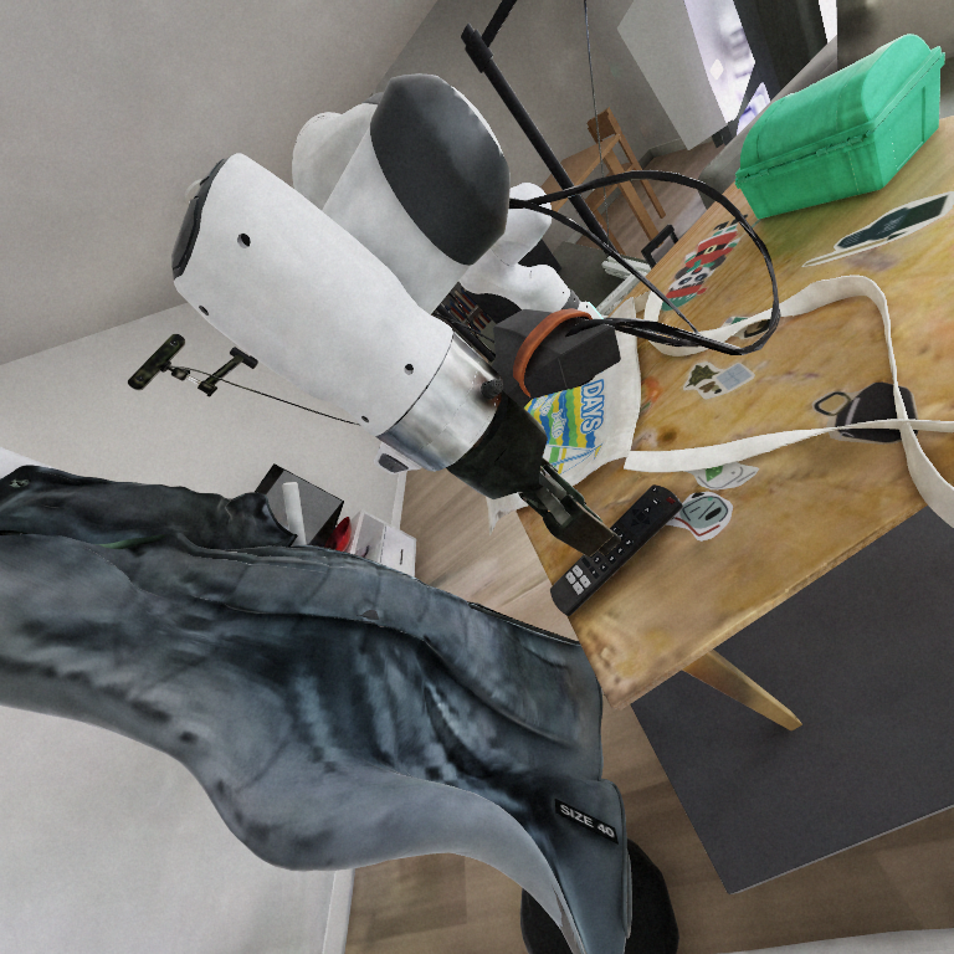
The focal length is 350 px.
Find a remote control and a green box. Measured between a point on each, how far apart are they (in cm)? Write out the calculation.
Remote control: at (646, 522), depth ≈ 32.9 cm
Green box: at (830, 129), depth ≈ 34.2 cm
Gap across the image ≈ 42.8 cm
Depth gap = 34.2 - 32.9 = 1.3 cm
Total distance = √(gap across the image² + depth gap²) = √(42.8² + 1.3²) = 42.8 cm
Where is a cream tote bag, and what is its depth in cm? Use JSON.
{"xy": [575, 419], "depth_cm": 50.8}
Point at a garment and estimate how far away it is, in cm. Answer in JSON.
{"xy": [409, 696], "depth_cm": 35.5}
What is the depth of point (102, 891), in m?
1.12
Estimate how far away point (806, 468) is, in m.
0.27
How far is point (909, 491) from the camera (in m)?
0.22
